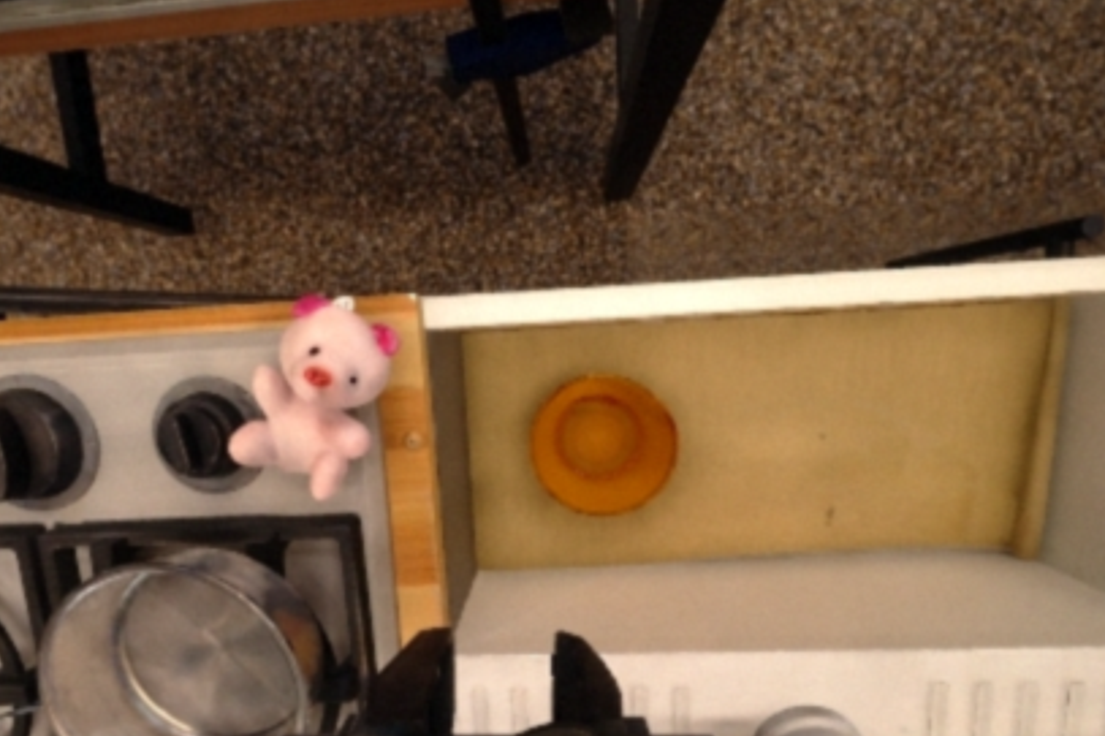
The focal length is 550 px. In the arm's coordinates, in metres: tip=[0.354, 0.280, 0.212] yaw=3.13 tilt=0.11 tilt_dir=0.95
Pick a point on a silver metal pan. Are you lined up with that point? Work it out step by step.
Silver metal pan: pixel (177, 731)
Spot straight below the gripper: (536, 497)
Error right in the picture ≈ -0.138 m
Error up in the picture ≈ -0.063 m
Picture right, in the arm's axes = (cos(yaw), sin(yaw)) = (cos(3.13), sin(3.13)) = (-1.000, 0.012)
Picture up, in the arm's axes = (-sin(yaw), cos(yaw)) = (-0.012, -1.000)
Move = error right × picture right + error up × picture up = -0.138 × (-1.000, 0.012) + (-0.063) × (-0.012, -1.000) = (0.139, 0.061) m
Target = tip + move = (0.354, 0.280) + (0.139, 0.061) = (0.493, 0.341) m
Distance to move = √(0.139² + 0.061²) = 0.152 m
Lined up (within 0.02 m)? 0.152 ≥ 0.02, so no
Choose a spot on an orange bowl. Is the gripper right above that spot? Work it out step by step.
Orange bowl: pixel (606, 471)
Spot straight below the gripper: (536, 497)
Error right in the picture ≈ 0.042 m
Error up in the picture ≈ 0.018 m
Picture right, in the arm's axes = (cos(yaw), sin(yaw)) = (cos(3.13), sin(3.13)) = (-1.000, 0.012)
Picture up, in the arm's axes = (-sin(yaw), cos(yaw)) = (-0.012, -1.000)
Move = error right × picture right + error up × picture up = 0.042 × (-1.000, 0.012) + 0.018 × (-0.012, -1.000) = (-0.042, -0.017) m
Target = tip + move = (0.354, 0.280) + (-0.042, -0.017) = (0.312, 0.263) m
Distance to move = √((-0.042)² + (-0.017)²) = 0.045 m
Lined up (within 0.02 m)? 0.045 ≥ 0.02, so no
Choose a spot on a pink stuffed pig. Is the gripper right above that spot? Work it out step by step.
Pink stuffed pig: pixel (316, 435)
Spot straight below the gripper: (536, 497)
Error right in the picture ≈ -0.073 m
Error up in the picture ≈ 0.061 m
Picture right, in the arm's axes = (cos(yaw), sin(yaw)) = (cos(3.13), sin(3.13)) = (-1.000, 0.012)
Picture up, in the arm's axes = (-sin(yaw), cos(yaw)) = (-0.012, -1.000)
Move = error right × picture right + error up × picture up = -0.073 × (-1.000, 0.012) + 0.061 × (-0.012, -1.000) = (0.072, -0.062) m
Target = tip + move = (0.354, 0.280) + (0.072, -0.062) = (0.426, 0.218) m
Distance to move = √(0.072² + (-0.062)²) = 0.095 m
Lined up (within 0.02 m)? 0.095 ≥ 0.02, so no
